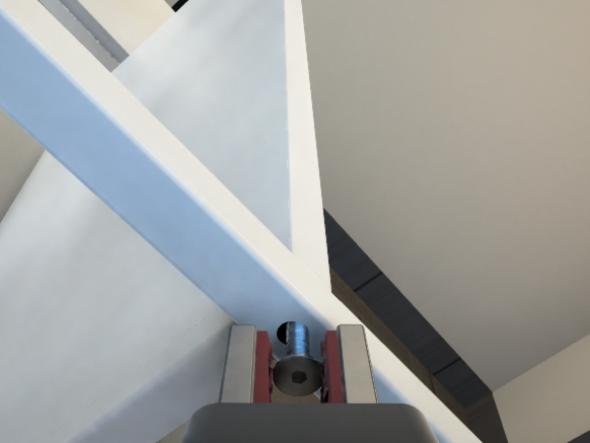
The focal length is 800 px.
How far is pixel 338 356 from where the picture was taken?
0.15 m

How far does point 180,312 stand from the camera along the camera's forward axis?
20.2 cm

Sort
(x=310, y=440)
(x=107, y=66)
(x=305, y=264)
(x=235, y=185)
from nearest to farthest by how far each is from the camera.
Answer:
(x=310, y=440) < (x=305, y=264) < (x=235, y=185) < (x=107, y=66)

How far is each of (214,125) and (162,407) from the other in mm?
145

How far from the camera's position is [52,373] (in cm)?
23.8

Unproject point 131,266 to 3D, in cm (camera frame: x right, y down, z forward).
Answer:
(-5.3, 1.4, 25.8)

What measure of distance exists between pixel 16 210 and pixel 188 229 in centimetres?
38.4

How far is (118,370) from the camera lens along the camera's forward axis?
204 mm

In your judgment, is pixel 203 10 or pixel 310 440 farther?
pixel 203 10

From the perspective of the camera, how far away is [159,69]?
0.50 metres

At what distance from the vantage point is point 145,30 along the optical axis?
0.90 m

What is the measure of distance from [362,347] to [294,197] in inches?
2.57

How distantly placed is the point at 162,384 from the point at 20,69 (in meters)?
0.08

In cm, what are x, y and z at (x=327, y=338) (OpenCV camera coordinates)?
(0.6, 2.2, 15.3)

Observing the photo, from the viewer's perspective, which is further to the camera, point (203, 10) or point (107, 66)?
point (107, 66)

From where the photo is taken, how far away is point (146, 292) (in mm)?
230

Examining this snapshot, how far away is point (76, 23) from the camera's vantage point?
79.4 centimetres
